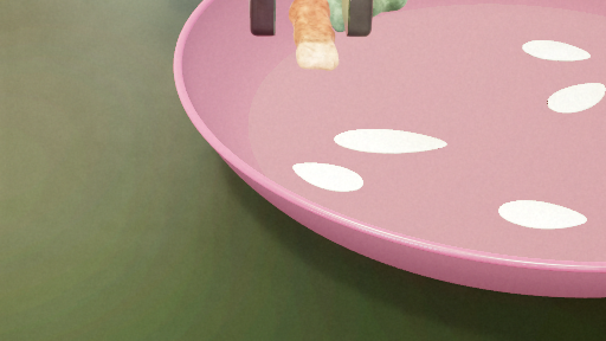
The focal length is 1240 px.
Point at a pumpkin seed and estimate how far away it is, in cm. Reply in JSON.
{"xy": [369, 143], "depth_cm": 31.4}
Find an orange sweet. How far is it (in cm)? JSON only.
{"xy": [308, 34], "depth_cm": 35.2}
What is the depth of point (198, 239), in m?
0.29
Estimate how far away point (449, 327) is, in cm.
26.2
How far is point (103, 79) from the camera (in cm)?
35.3
